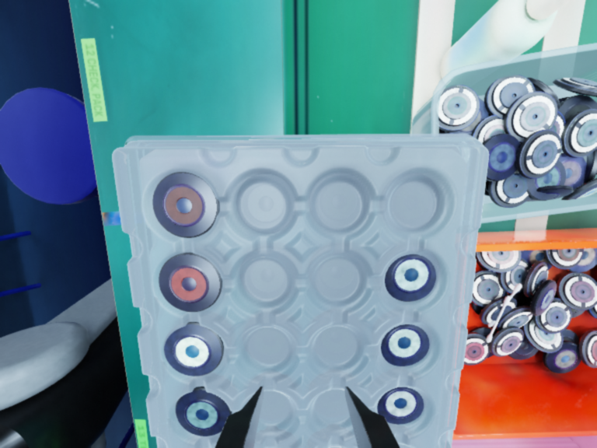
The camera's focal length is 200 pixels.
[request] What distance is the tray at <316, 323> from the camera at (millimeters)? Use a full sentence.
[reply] In this image, the depth of the tray at <316, 323> is roughly 163 millimeters.
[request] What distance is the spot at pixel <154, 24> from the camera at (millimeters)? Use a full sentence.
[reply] In this image, the depth of the spot at pixel <154, 24> is roughly 243 millimeters.
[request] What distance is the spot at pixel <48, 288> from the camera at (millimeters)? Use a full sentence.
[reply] In this image, the depth of the spot at pixel <48, 288> is roughly 1106 millimeters.
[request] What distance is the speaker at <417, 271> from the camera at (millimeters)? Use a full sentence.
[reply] In this image, the depth of the speaker at <417, 271> is roughly 164 millimeters.
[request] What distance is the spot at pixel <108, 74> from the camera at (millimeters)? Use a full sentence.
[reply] In this image, the depth of the spot at pixel <108, 74> is roughly 252 millimeters.
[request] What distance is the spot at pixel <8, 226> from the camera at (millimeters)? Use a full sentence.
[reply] In this image, the depth of the spot at pixel <8, 226> is roughly 1059 millimeters.
